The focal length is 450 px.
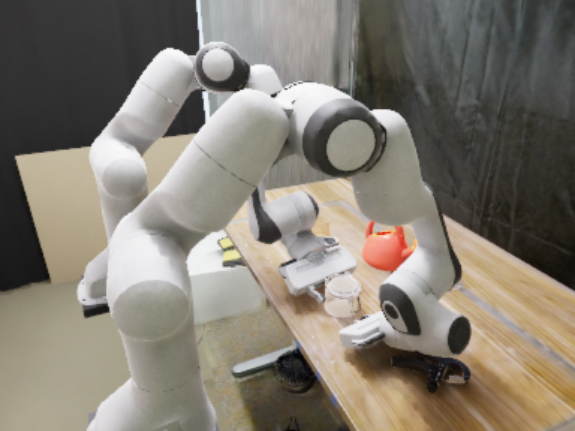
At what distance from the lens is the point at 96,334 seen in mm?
2358

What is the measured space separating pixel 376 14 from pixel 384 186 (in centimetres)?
128.6

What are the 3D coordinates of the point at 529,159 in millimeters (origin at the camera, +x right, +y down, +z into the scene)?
(668, -155, 1250)

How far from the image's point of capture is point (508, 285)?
121.0 centimetres

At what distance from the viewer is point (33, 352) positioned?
2.25 m

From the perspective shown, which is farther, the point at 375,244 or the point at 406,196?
the point at 375,244

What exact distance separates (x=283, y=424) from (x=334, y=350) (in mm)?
1025

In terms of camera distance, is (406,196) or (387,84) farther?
(387,84)

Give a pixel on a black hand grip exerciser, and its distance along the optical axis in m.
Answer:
[449,362], 0.932 m

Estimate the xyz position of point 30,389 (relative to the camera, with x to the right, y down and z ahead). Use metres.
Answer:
(-1.150, 0.780, 2.031)

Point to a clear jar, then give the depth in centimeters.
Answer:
(346,288), 106.8 centimeters

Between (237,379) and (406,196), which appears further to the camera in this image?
(237,379)

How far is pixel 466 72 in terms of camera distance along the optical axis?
1.41 m

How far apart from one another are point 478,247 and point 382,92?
0.74m

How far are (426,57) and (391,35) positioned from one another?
20.3cm

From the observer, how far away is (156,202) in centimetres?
62.9

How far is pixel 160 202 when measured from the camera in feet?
2.03

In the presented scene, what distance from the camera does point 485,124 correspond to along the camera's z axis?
4.494 ft

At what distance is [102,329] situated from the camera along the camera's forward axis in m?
2.39
